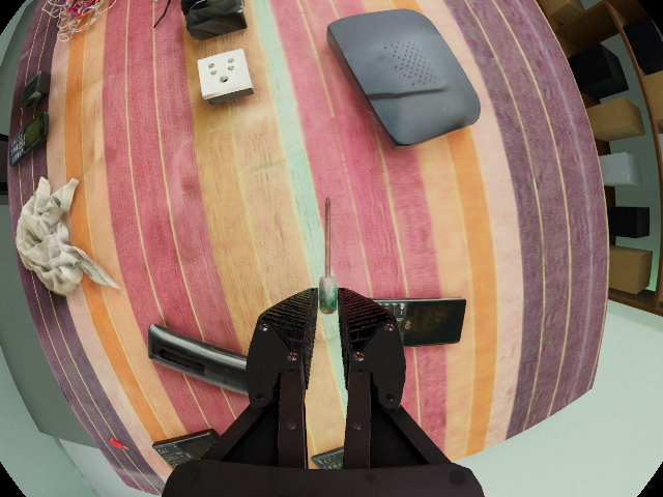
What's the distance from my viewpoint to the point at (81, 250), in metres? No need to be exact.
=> Around 0.23 metres.
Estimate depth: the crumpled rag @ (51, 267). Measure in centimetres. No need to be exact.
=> That's 21 centimetres.
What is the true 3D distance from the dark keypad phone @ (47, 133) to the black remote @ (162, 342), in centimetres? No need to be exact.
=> Estimated: 34 centimetres.
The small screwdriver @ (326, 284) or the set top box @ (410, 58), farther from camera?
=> I'd go with the set top box.
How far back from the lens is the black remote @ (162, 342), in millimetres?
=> It's about 235 millimetres away.
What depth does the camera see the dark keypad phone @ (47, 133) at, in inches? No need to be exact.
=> It's roughly 8 inches from the lens.
